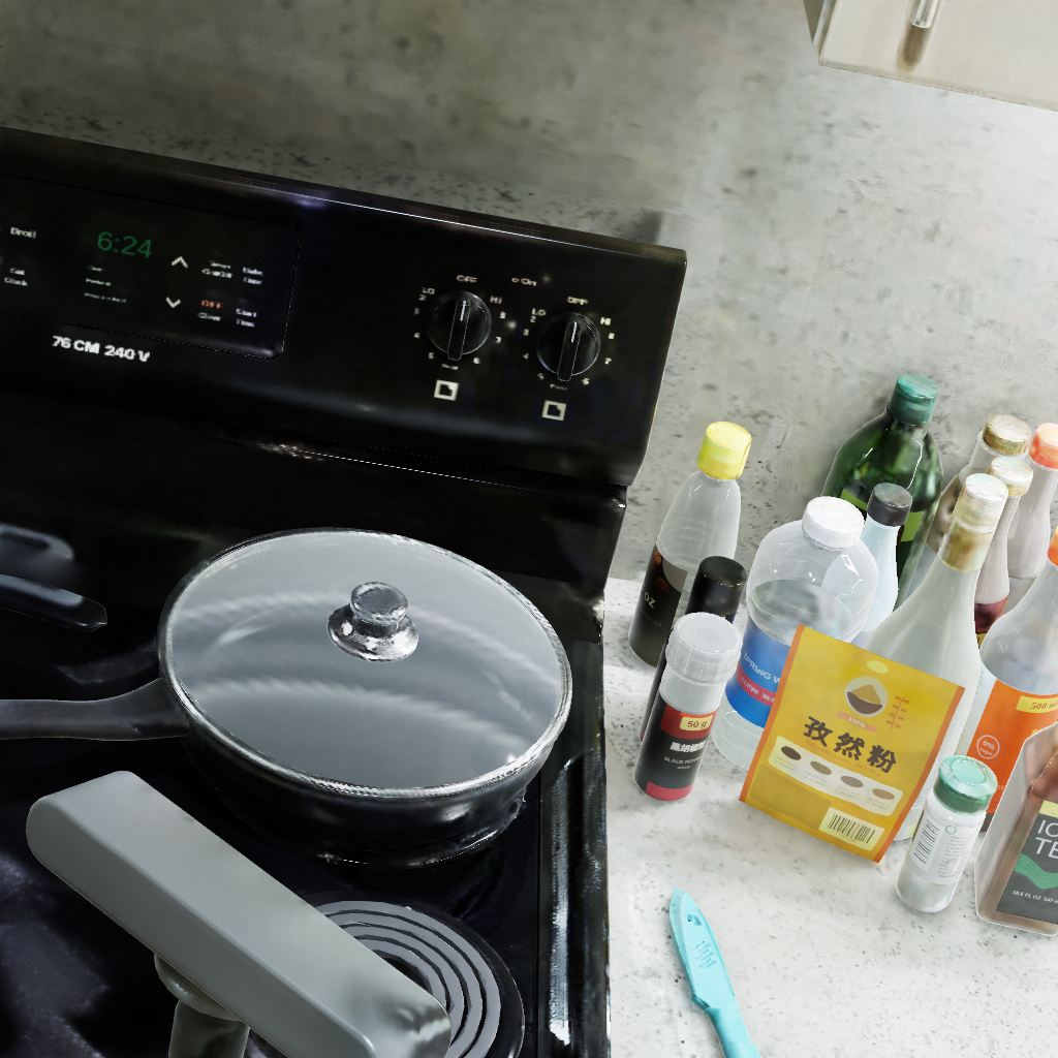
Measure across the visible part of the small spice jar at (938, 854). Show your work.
Physical span: about 4.0 cm
Edges: (909, 842), (964, 865)
Span in the image = sqrt((964 - 909)^2 + (865 - 842)^2) = 60 px
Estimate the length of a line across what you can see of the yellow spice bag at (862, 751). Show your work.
Physical span: about 11.6 cm
Edges: (768, 714), (927, 777)
Span in the image = sqrt((927 - 768)^2 + (777 - 714)^2) = 171 px
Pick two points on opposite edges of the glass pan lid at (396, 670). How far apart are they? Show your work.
Physical span: about 27.0 cm
Edges: (159, 623), (570, 705)
Span in the image = sqrt((570 - 159)^2 + (705 - 623)^2) = 419 px
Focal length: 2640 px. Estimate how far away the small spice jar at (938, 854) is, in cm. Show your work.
Depth = focal length * physical span / span in the image = 2640 * 4.0 / 60 = 176.0 cm
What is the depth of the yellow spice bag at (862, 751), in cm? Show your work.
Depth = focal length * physical span / span in the image = 2640 * 11.6 / 171 = 179.1 cm
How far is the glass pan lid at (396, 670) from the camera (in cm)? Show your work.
Depth = focal length * physical span / span in the image = 2640 * 27.0 / 419 = 170.1 cm
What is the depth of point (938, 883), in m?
1.797
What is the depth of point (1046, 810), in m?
1.756
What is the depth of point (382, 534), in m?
1.821
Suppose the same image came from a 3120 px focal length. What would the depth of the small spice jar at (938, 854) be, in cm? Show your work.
Depth = focal length * physical span / span in the image = 3120 * 4.0 / 60 = 208.0 cm
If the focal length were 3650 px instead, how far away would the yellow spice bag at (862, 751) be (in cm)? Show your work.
Depth = focal length * physical span / span in the image = 3650 * 11.6 / 171 = 247.6 cm
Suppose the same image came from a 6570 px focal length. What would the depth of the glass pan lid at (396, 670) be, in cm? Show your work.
Depth = focal length * physical span / span in the image = 6570 * 27.0 / 419 = 423.4 cm
